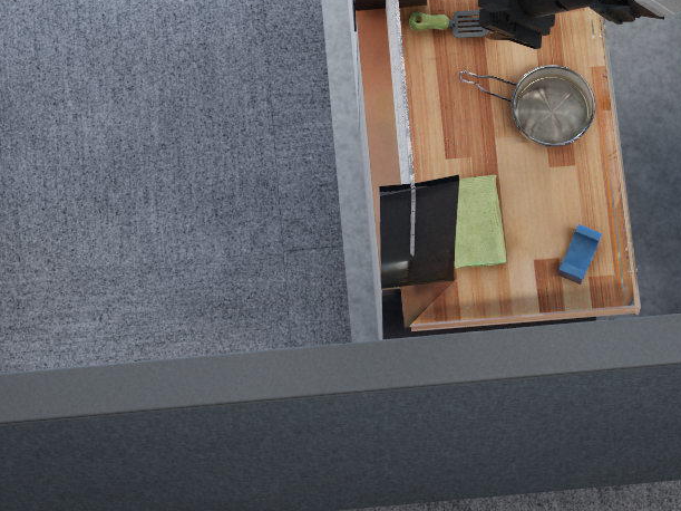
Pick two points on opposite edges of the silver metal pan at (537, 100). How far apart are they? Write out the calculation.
Real span ≈ 8.1 cm
Edges: (512, 114), (556, 64)
Span in the image = √((556 - 512)² + (114 - 64)²) = 67 px
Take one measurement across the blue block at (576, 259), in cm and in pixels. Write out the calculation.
Real span ≈ 6.5 cm
Edges: (568, 279), (590, 228)
Span in the image = √((590 - 568)² + (279 - 228)²) = 56 px
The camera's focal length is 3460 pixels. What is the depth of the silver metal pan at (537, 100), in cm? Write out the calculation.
Distance = focal length × real span / span in the image = 3460 × 8.1 / 67 = 418.3 cm
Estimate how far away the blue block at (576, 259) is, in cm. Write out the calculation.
Distance = focal length × real span / span in the image = 3460 × 6.5 / 56 = 401.6 cm
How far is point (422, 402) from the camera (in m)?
3.87
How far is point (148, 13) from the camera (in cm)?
472.9
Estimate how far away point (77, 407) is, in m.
3.77
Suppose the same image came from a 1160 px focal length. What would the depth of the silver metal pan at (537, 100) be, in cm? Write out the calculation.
Distance = focal length × real span / span in the image = 1160 × 8.1 / 67 = 140.2 cm
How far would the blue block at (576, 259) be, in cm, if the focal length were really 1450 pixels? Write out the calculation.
Distance = focal length × real span / span in the image = 1450 × 6.5 / 56 = 168.3 cm
